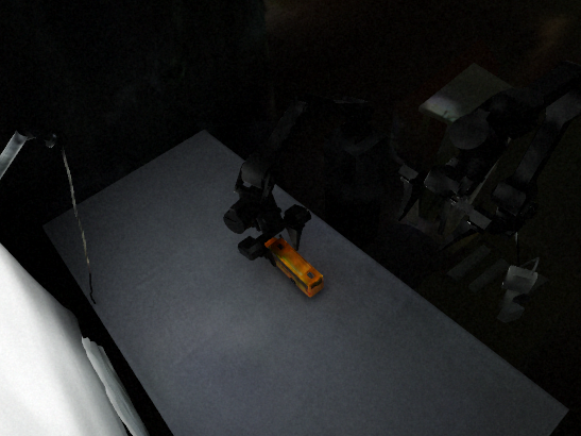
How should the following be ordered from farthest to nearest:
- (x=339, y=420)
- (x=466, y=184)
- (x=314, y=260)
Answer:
1. (x=314, y=260)
2. (x=339, y=420)
3. (x=466, y=184)

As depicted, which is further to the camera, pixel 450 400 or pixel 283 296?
pixel 283 296

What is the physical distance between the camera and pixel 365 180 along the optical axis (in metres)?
1.525

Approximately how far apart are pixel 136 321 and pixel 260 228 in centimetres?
37.3

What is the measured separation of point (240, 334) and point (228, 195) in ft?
1.430

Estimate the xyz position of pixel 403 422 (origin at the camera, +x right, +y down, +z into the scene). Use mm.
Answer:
(211, 387, 927)

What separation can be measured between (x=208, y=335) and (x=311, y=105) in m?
0.575

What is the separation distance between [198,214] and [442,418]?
0.765 m

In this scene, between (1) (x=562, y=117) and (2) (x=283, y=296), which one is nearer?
(1) (x=562, y=117)

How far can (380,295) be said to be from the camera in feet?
3.615

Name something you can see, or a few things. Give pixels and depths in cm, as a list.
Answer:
- orange toy bus [311,283]: 106.8 cm

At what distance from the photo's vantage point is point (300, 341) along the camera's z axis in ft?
3.412

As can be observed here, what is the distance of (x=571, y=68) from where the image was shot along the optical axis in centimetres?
85.7

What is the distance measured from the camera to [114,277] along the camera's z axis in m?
1.179

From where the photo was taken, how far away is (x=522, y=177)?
3.460 feet

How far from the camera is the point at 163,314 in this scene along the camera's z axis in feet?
3.616

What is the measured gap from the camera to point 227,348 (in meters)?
1.039

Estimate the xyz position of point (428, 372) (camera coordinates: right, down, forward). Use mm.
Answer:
(276, 311, 984)
